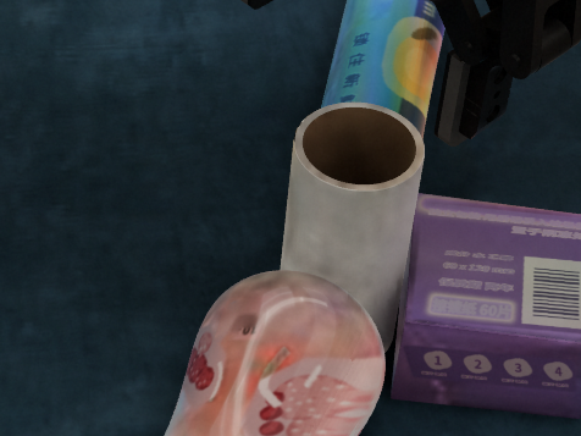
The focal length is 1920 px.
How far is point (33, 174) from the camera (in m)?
0.803
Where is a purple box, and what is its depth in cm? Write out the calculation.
Pixel: (491, 310)
Edge pixels: (493, 410), (515, 205)
Apparent size = √((515 − 493)² + (410 − 205)²) = 206 px
Physical size ≈ 7.9 cm
Depth = focal length × physical size / apparent size = 1920 × 7.9 / 206 = 73.6 cm
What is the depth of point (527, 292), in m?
0.702
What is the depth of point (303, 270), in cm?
70.0
